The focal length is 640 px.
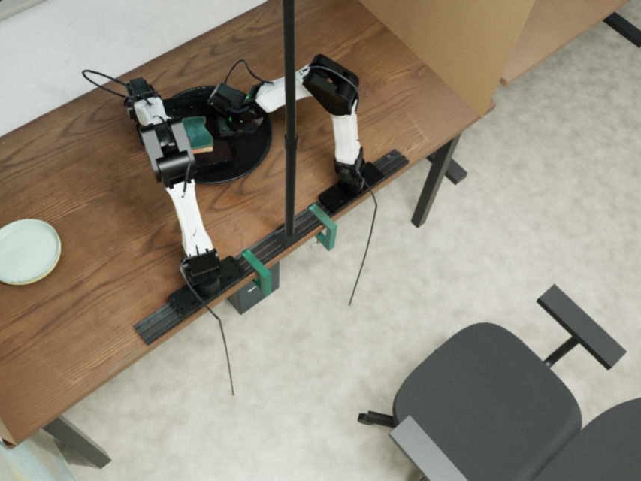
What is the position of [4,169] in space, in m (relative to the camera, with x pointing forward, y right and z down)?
(1.809, -0.886, -0.199)

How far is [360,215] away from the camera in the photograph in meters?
2.680

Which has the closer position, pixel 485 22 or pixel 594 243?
pixel 485 22

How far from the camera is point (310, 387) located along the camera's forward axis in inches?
91.12

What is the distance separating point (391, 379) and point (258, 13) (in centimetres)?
138.3

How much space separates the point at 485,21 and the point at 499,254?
1.121 m

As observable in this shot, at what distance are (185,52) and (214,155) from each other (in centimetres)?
45.5

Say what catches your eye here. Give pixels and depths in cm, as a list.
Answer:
- pale green plate [36,241]: 168.7 cm

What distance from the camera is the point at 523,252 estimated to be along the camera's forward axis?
264.2 centimetres

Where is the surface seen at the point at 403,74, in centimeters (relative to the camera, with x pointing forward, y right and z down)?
(208.1, 27.1, -54.3)

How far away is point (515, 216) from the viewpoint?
272.6 centimetres

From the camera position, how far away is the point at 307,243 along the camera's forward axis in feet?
8.529

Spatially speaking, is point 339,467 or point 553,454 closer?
point 553,454

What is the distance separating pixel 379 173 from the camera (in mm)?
1840

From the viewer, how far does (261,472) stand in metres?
2.164

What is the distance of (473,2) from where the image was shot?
1780 mm

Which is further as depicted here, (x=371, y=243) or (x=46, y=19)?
(x=371, y=243)

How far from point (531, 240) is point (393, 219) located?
1.944ft
